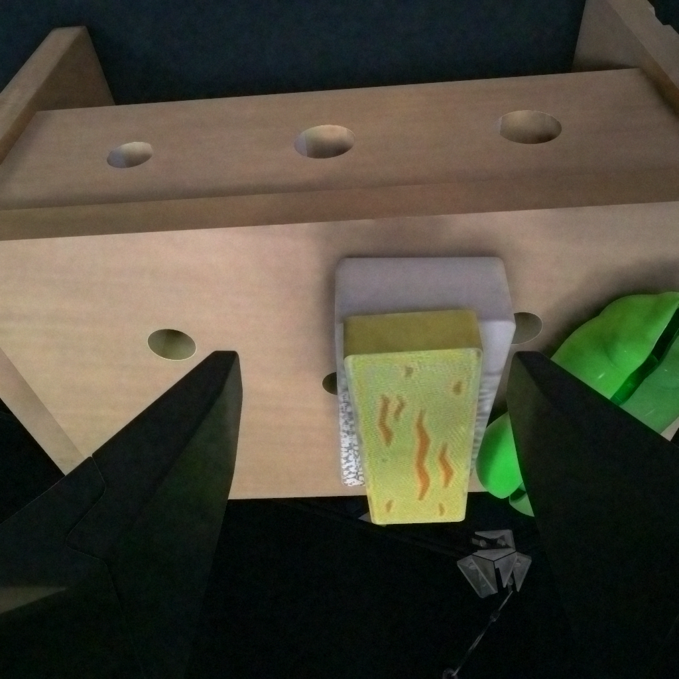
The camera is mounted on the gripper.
> The yellow sushi topping at (412,391) and the surface at (312,510): which one is nearer to the camera?
The yellow sushi topping at (412,391)
> The surface at (325,233) and the surface at (211,433): which one is nearer to the camera?
The surface at (211,433)
> The surface at (89,191) and the surface at (563,642): which one is nearer to the camera?
The surface at (89,191)
> Tell me the distance from the viewpoint to the surface at (466,374). Report lengths in cm. A rough figure will do.
~12 cm
> Say the depth of the surface at (626,251). Report lengths in cm. A rough figure will do.
~14 cm
> Checking: how far is the surface at (325,233) from the surface at (89,191)? Report lengths in cm. A rough figure will do.
~7 cm
